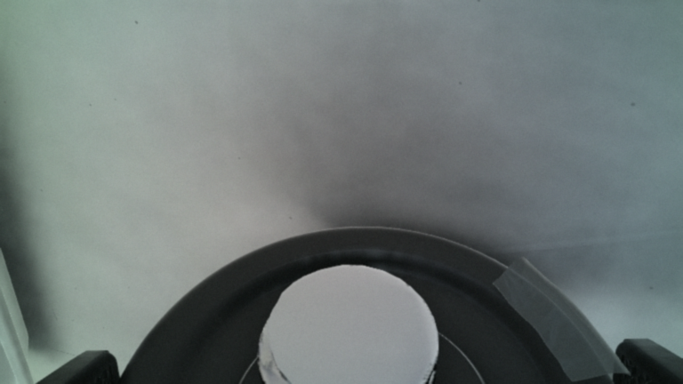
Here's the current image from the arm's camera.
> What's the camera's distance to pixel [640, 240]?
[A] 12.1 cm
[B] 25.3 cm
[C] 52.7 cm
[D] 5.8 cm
[A] 12.1 cm
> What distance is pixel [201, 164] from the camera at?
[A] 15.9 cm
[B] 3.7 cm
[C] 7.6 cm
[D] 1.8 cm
[A] 15.9 cm
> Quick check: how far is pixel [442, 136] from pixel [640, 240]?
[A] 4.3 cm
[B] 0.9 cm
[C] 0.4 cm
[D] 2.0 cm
[A] 4.3 cm
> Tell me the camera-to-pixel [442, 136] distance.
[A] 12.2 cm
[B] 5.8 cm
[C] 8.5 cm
[A] 12.2 cm
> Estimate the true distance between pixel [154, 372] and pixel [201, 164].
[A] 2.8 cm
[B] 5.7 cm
[B] 5.7 cm
